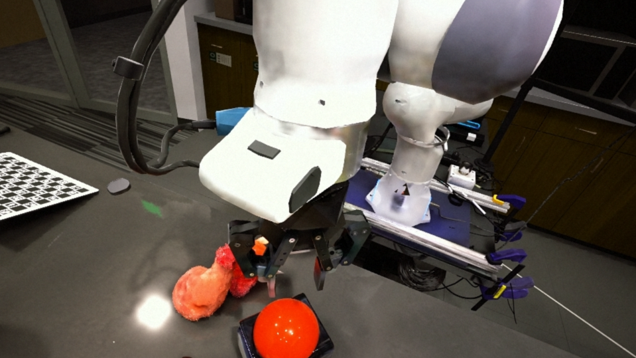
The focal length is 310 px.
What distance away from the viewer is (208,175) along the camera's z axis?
18.5 cm

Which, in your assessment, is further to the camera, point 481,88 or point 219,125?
point 219,125

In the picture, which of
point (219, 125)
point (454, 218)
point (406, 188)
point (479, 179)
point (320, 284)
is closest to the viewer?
point (219, 125)

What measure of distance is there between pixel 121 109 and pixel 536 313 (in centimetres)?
210.3

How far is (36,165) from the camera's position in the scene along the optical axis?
2.433 ft

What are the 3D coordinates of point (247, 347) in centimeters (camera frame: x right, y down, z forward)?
(-9.6, 22.8, 41.5)

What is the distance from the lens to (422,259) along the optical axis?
808mm

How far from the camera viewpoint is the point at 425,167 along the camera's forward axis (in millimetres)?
727

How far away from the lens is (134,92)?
0.16 metres

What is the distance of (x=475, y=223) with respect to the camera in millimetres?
916

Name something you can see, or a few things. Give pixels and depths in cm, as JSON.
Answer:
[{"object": "red-orange button", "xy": [264, 338], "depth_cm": 39.5}, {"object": "checkerboard calibration board", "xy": [0, 194], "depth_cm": 60.1}]

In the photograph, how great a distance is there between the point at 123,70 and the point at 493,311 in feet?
6.44

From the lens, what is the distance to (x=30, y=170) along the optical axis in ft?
2.34

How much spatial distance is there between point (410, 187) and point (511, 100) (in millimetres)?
1414

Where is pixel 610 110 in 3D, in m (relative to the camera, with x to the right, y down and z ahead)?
(0.793, -0.185, 0.840)

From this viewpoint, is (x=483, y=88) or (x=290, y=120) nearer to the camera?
(x=290, y=120)

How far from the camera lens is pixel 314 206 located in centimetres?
23.8
